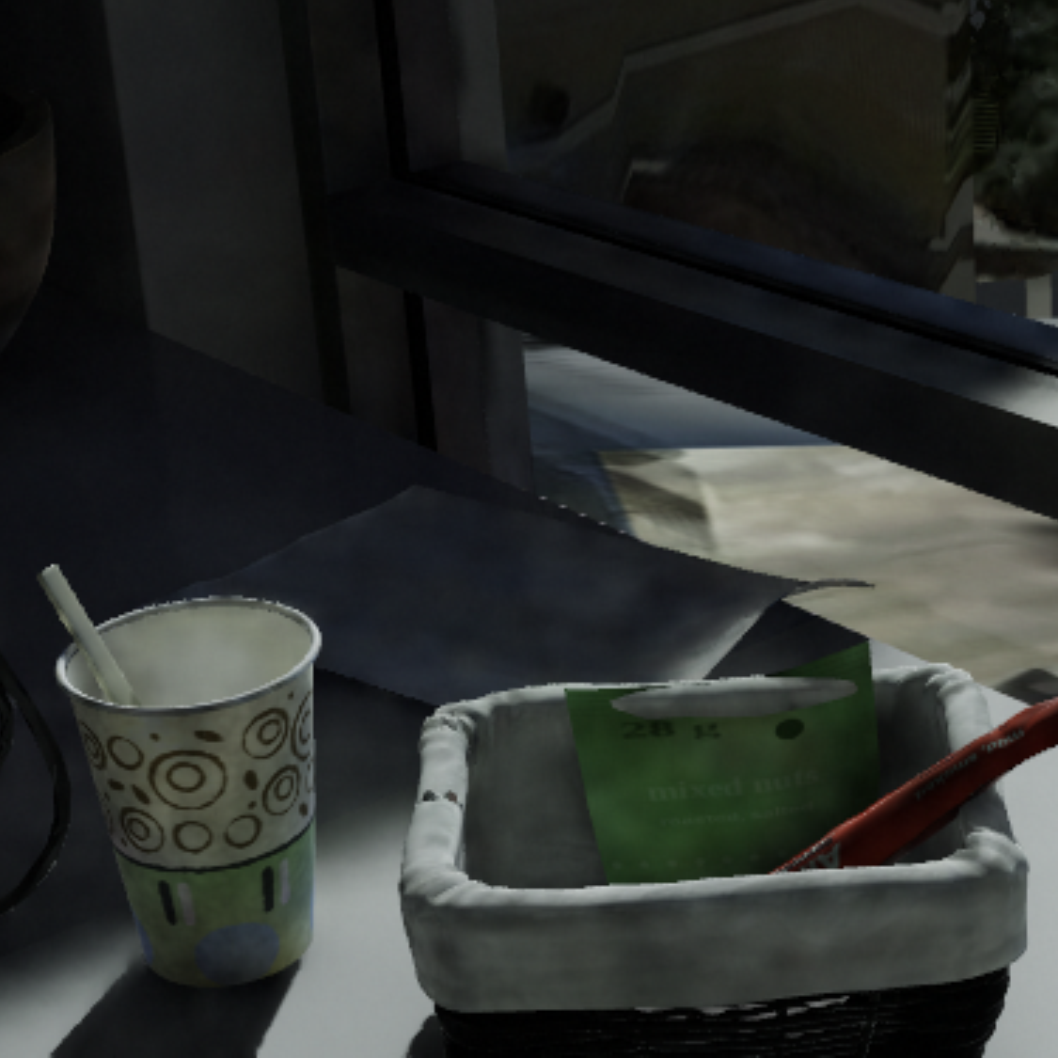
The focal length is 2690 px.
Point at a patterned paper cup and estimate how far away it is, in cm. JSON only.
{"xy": [196, 760], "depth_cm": 87.9}
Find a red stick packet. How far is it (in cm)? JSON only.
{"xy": [890, 822], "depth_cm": 82.7}
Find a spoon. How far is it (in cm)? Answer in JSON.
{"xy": [111, 681], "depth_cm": 91.9}
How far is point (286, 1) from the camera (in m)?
1.614
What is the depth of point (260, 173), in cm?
164.7
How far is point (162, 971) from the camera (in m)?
0.930
